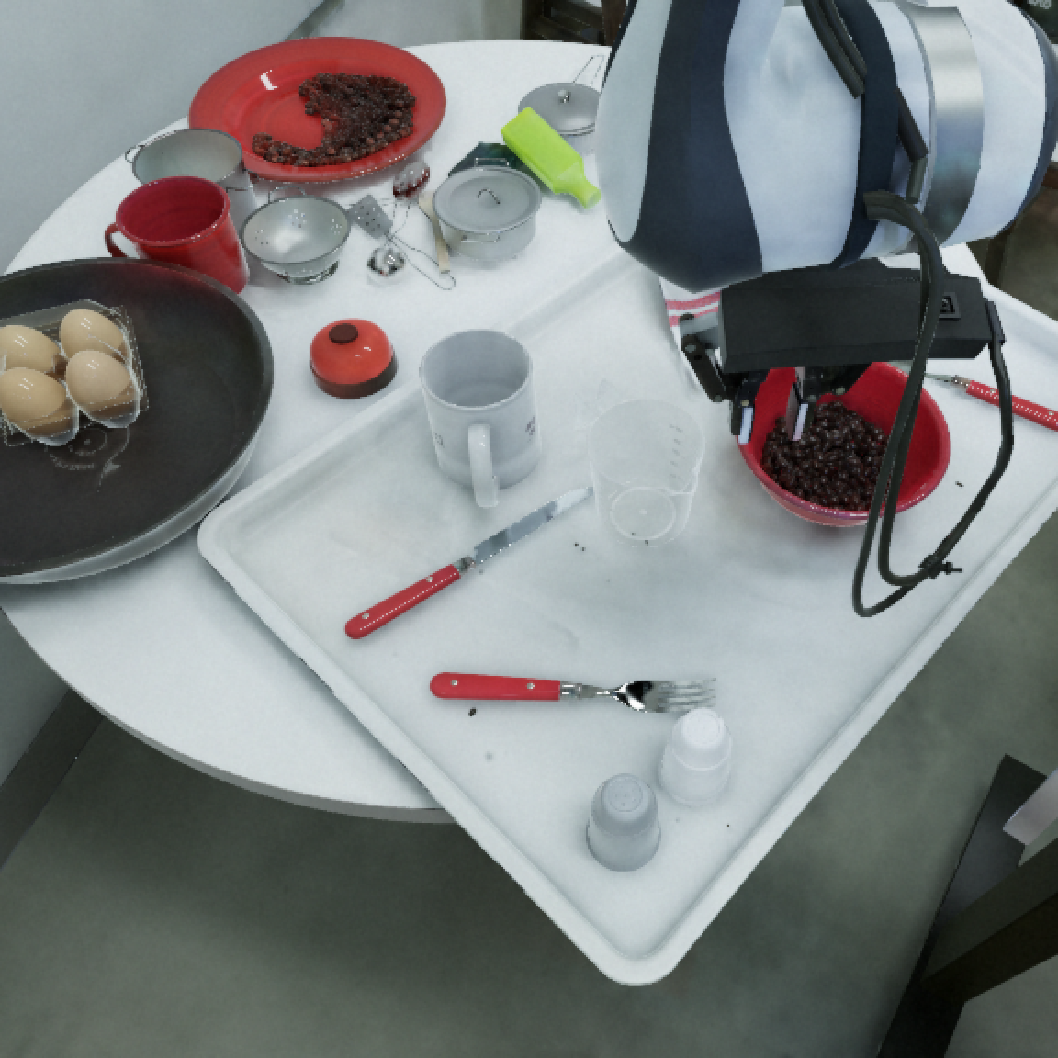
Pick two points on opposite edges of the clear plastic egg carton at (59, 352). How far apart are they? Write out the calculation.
Physical span ≈ 10.0 cm
Endpoints: (50, 308), (76, 433)
Span in pixels = √((76 - 50)² + (433 - 308)²) = 128 px
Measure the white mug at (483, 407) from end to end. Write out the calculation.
Physical span ≈ 12.3 cm
Endpoints: (466, 329), (502, 490)
Span in pixels = √((502 - 466)² + (490 - 329)²) = 165 px
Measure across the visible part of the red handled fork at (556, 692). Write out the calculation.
Physical span ≈ 16.0 cm
Endpoints: (430, 689), (672, 695)
Span in pixels = √((672 - 430)² + (695 - 689)²) = 242 px
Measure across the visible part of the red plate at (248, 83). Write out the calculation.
Physical span ≈ 25.9 cm
Endpoints: (189, 110), (446, 110)
Span in pixels = 446 - 189 = 257 px
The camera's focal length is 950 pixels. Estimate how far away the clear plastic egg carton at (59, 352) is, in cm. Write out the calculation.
Distance = focal length · physical span / span in pixels = 950 · 10.0 / 128 = 74.2 cm
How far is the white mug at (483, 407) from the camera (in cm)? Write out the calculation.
Distance = focal length · physical span / span in pixels = 950 · 12.3 / 165 = 70.8 cm
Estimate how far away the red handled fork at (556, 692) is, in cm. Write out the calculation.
Distance = focal length · physical span / span in pixels = 950 · 16.0 / 242 = 62.8 cm
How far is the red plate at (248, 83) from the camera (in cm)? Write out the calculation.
Distance = focal length · physical span / span in pixels = 950 · 25.9 / 257 = 95.7 cm
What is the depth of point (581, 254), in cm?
90.1
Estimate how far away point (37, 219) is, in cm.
104.4
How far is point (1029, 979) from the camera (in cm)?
122.7
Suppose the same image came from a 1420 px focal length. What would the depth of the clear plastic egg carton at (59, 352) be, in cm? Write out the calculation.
Distance = focal length · physical span / span in pixels = 1420 · 10.0 / 128 = 110.9 cm
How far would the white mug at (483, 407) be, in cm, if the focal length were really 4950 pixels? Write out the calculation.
Distance = focal length · physical span / span in pixels = 4950 · 12.3 / 165 = 369.0 cm
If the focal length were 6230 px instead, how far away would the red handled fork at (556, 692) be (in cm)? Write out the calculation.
Distance = focal length · physical span / span in pixels = 6230 · 16.0 / 242 = 411.9 cm
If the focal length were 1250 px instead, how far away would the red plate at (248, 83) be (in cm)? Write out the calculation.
Distance = focal length · physical span / span in pixels = 1250 · 25.9 / 257 = 126.0 cm
